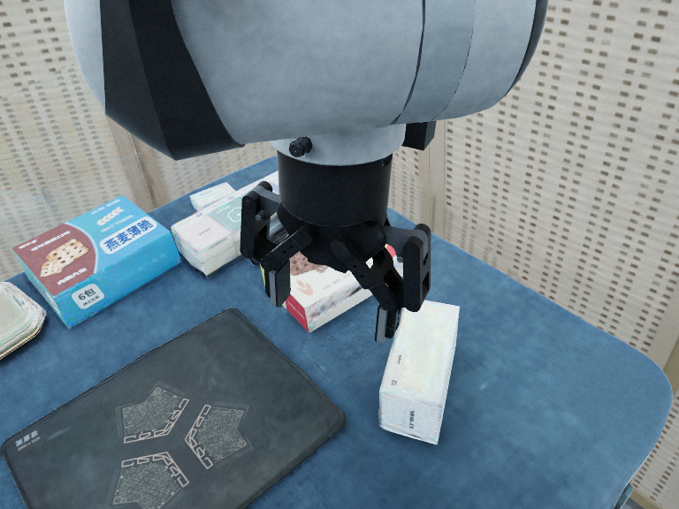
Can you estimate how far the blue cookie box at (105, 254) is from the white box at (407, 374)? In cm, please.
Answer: 40.6
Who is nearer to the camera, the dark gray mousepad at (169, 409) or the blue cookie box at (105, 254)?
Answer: dark gray mousepad
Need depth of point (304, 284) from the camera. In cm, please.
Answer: 66.0
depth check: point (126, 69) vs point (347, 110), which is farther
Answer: point (347, 110)
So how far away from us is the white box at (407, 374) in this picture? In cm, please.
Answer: 53.0
